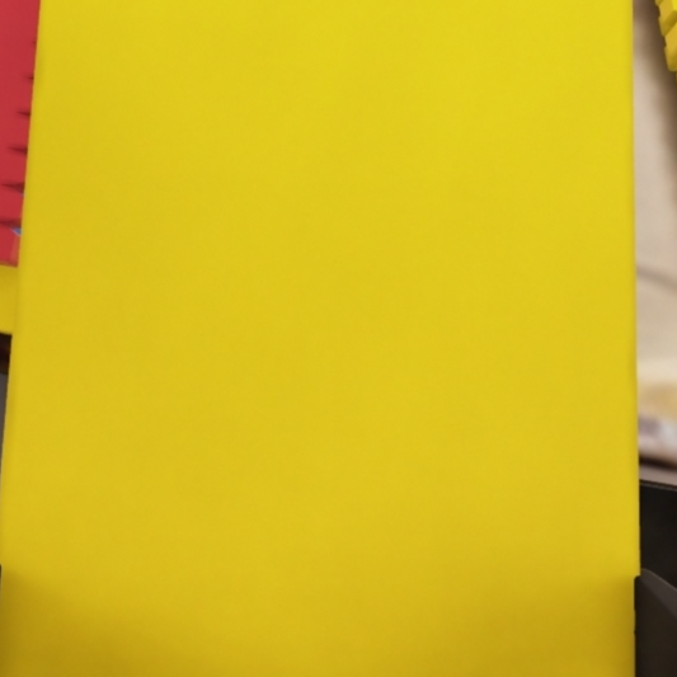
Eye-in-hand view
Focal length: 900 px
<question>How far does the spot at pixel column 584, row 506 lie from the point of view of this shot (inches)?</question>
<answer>4.2 in</answer>
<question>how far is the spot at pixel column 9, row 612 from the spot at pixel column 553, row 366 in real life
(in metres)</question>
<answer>0.070 m</answer>
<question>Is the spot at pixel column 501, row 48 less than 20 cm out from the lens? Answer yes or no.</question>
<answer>yes</answer>
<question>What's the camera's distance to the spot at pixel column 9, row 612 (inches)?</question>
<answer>4.1 in</answer>
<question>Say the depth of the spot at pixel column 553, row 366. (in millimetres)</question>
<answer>108 mm</answer>
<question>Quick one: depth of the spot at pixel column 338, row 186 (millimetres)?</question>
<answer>110 mm</answer>
